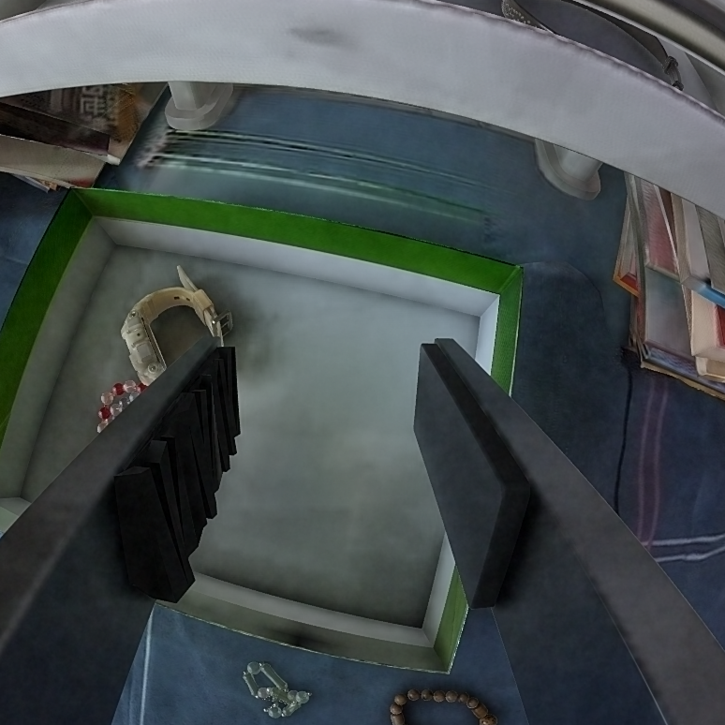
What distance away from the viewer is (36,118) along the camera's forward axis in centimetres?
25.6

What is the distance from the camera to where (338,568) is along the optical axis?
0.770ft

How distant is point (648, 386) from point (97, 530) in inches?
13.04

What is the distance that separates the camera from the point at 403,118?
361mm

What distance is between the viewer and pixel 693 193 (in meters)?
0.080

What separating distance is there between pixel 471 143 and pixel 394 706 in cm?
43.2

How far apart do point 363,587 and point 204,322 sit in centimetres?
18.7

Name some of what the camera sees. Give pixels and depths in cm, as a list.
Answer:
- cream wristwatch (142, 337): 22.5 cm
- brown wooden bead bracelet (485, 718): 20.1 cm
- book (656, 325): 23.6 cm

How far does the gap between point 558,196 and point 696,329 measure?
185 mm

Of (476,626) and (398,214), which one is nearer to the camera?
(476,626)

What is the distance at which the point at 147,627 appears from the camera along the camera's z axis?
215 millimetres

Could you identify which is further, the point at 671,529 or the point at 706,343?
the point at 671,529

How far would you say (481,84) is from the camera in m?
0.071

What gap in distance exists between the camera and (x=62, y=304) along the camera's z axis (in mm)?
244

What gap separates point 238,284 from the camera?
0.935 ft

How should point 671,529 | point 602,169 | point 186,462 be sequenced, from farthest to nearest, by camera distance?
1. point 602,169
2. point 671,529
3. point 186,462

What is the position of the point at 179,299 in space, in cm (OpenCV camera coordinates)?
(-11.6, -4.1, 26.4)

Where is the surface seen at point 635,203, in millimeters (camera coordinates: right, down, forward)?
(204, -118, 272)
